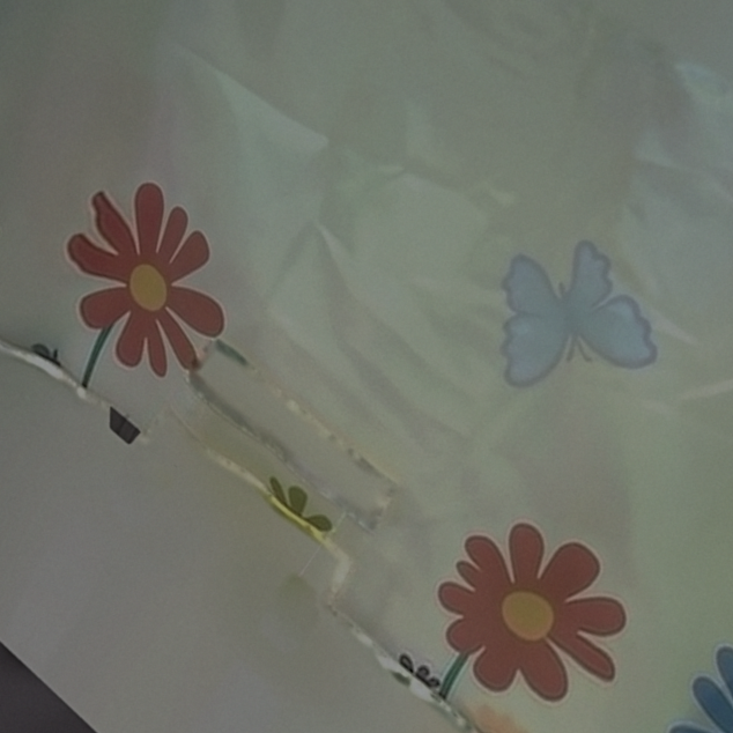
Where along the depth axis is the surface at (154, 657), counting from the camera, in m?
Looks like 0.95 meters.
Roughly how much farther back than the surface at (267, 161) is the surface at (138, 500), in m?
by 0.16 meters
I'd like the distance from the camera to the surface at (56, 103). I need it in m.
0.82 meters, roughly.
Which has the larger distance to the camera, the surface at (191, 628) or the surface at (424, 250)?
The surface at (191, 628) lies farther out.
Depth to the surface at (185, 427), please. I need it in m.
It's 0.86 meters away.
